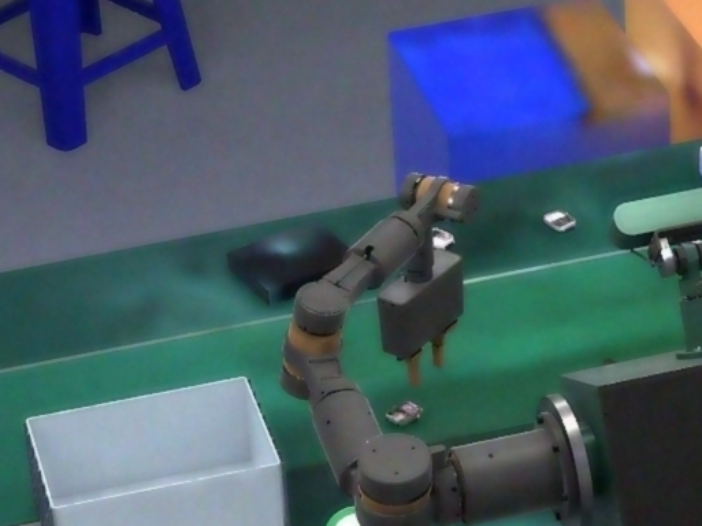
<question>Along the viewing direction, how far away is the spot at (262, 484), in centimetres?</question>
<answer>411 centimeters.</answer>
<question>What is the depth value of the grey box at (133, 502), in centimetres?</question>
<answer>407 centimeters.</answer>
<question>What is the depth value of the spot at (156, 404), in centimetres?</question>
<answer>426 centimeters.</answer>
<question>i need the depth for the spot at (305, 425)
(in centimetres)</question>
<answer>441 centimeters.</answer>
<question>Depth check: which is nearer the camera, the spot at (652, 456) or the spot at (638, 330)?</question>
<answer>The spot at (652, 456).</answer>
